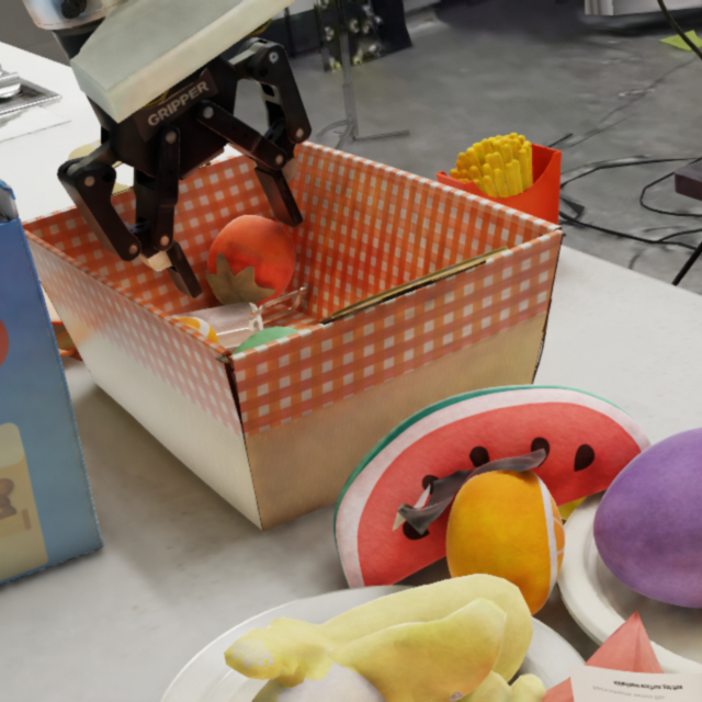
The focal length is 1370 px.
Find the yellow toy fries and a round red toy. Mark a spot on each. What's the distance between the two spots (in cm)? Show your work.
Yellow toy fries: pixel (506, 172), depth ≈ 81.8 cm
Round red toy: pixel (264, 249), depth ≈ 79.1 cm
Offset in the image plane ≈ 15.2 cm
Depth offset = 81.8 - 79.1 = 2.7 cm
Straight-line distance = √(offset in the image plane² + depth offset²) = √(15.2² + 2.7²) = 15.4 cm
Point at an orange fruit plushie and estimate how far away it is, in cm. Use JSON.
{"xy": [505, 508], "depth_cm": 51.0}
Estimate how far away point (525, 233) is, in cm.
64.0
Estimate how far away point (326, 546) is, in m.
0.60
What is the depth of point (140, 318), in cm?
63.8
